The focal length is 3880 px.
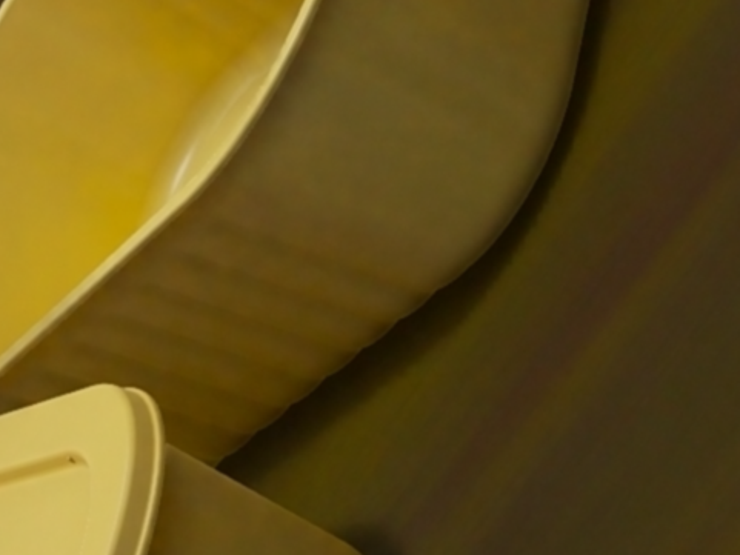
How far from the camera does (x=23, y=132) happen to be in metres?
1.032

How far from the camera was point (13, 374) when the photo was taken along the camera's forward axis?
0.886m

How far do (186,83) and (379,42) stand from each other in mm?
239

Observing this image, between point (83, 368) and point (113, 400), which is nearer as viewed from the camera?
point (113, 400)

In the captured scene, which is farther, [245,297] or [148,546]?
[245,297]

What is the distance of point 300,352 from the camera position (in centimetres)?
86.7

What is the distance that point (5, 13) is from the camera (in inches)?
40.40

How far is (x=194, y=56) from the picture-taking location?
1.030m

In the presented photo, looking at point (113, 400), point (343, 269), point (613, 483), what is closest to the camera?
point (613, 483)

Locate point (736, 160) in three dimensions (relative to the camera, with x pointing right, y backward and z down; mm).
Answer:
(70, -741, -22)

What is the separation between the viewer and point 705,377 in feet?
2.334

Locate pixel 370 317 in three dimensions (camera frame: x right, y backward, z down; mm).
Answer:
(0, -852, 9)

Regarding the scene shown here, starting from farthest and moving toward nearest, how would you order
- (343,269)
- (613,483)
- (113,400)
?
(343,269) → (113,400) → (613,483)

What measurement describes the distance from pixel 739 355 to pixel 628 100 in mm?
112

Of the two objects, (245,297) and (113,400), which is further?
(245,297)

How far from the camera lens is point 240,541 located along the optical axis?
30.48 inches

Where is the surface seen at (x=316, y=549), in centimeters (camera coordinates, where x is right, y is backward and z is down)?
(-1.1, -79.0, 5.5)

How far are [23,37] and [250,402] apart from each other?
0.585 ft

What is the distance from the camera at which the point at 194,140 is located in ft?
3.420

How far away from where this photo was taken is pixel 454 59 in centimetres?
81.0

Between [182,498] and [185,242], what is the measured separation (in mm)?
78

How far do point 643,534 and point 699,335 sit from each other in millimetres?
41

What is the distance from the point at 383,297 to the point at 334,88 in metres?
0.062
